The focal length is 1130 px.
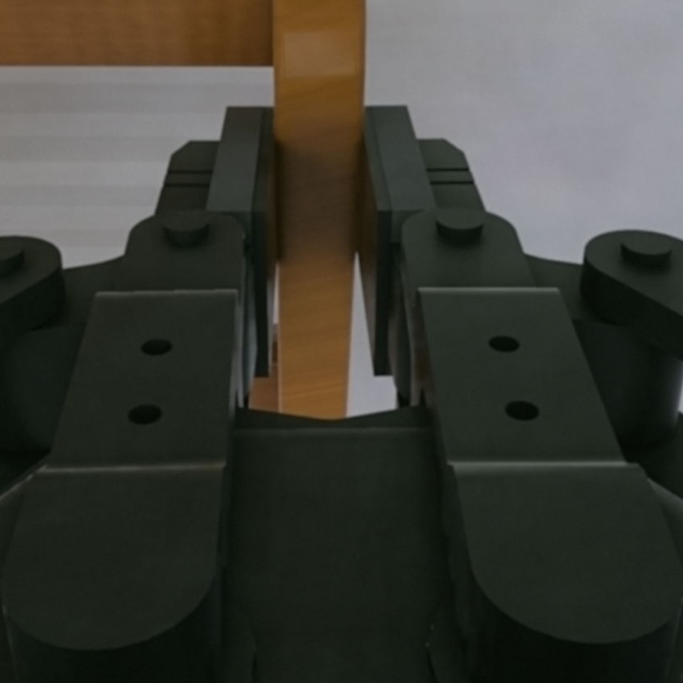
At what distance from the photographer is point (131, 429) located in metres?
0.08

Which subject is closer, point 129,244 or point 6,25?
point 129,244

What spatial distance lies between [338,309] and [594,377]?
0.192ft

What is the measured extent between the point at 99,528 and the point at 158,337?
25mm

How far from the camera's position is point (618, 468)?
0.238 feet

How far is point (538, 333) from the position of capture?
3.58 inches

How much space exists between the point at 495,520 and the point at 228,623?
0.059ft

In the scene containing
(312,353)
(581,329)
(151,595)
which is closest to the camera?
(151,595)

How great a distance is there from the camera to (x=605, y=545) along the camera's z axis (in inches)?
2.61

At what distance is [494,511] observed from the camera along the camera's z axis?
0.07 meters

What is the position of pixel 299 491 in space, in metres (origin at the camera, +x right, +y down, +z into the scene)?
(-0.003, 0.011, 0.083)

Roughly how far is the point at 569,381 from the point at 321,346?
0.09 metres

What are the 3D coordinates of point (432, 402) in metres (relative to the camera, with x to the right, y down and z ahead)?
(0.007, 0.005, 0.086)

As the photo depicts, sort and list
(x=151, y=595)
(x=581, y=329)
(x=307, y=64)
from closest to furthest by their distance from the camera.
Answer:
(x=151, y=595) < (x=581, y=329) < (x=307, y=64)

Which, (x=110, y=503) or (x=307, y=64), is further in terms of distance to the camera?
(x=307, y=64)

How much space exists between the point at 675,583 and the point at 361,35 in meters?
0.09

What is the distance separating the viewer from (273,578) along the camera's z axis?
0.249 feet

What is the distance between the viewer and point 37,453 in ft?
0.38

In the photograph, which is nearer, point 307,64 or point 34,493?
point 34,493

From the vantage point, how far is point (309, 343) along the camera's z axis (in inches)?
6.79

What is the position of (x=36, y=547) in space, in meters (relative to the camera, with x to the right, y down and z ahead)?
(-0.018, 0.012, 0.066)

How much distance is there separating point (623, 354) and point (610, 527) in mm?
48

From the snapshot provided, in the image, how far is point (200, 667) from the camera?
0.211ft
